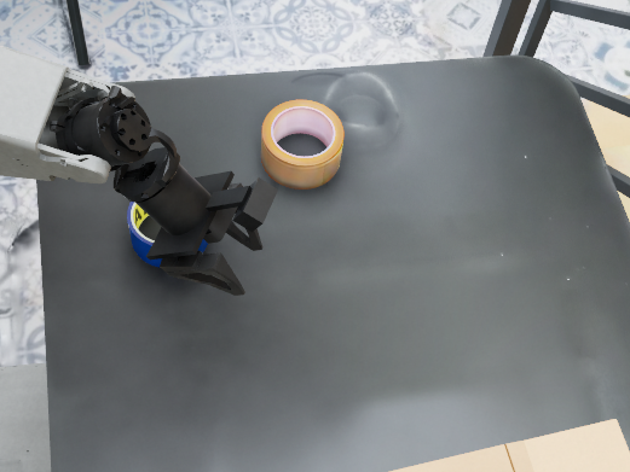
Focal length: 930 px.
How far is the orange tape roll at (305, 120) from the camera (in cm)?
118.1
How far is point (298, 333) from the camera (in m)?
1.066
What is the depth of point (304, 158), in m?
1.123
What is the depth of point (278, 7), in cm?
227.2
